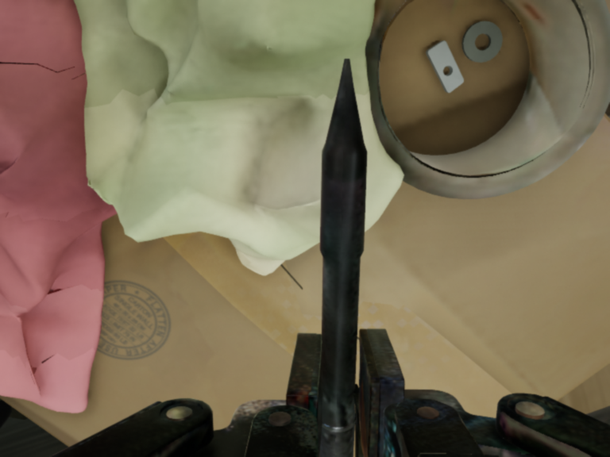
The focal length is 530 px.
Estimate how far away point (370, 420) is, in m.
0.112
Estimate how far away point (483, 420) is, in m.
0.101
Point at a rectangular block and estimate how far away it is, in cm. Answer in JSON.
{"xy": [438, 60], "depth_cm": 24.9}
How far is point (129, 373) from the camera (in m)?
0.292
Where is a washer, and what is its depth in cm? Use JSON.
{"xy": [478, 57], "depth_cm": 25.0}
